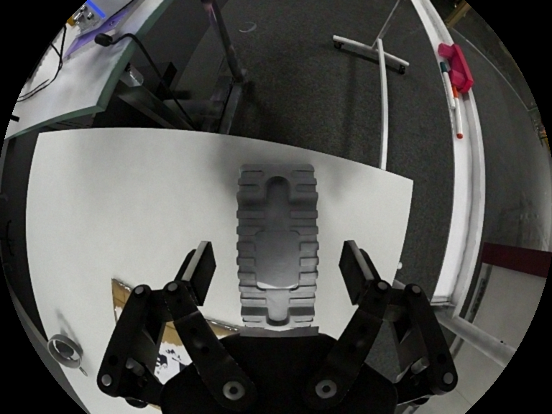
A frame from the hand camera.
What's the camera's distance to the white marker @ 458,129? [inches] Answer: approx. 9.2 in
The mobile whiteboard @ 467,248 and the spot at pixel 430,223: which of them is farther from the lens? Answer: the spot at pixel 430,223
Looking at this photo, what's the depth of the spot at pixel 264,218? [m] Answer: approx. 0.126 m
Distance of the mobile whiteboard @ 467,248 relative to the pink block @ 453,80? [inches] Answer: approx. 13.9 in
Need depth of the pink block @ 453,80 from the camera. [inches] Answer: approx. 8.8 in
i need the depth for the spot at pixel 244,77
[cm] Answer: approx. 82.9 cm
